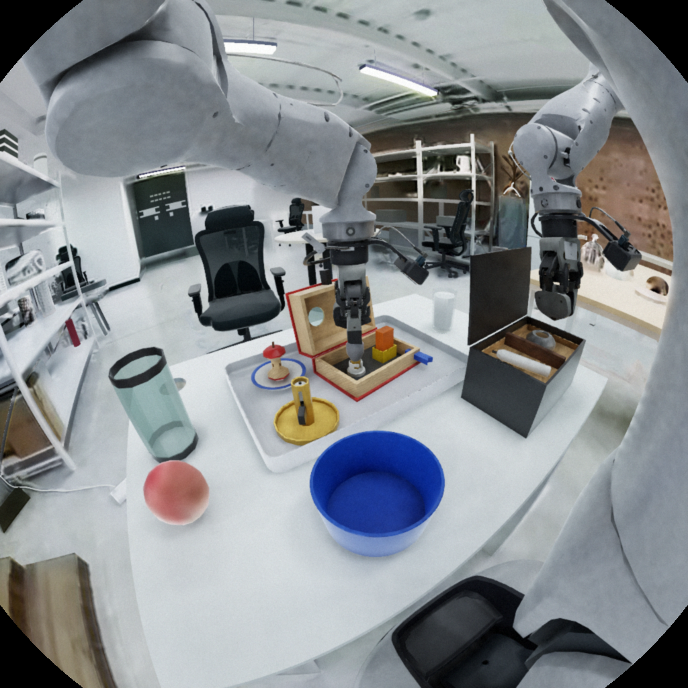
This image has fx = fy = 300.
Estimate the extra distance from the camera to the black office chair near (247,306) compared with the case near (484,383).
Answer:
58.0 in
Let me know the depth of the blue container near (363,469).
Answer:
12.9 in
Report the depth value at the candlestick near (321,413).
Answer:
16.9 in
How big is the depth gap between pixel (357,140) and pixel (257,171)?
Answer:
3.1 in
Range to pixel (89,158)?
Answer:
3.7 in
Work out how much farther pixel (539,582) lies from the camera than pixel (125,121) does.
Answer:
1.7 in
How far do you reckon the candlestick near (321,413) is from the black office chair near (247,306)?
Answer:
62.9 in
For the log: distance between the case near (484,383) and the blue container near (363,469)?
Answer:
8.4 in
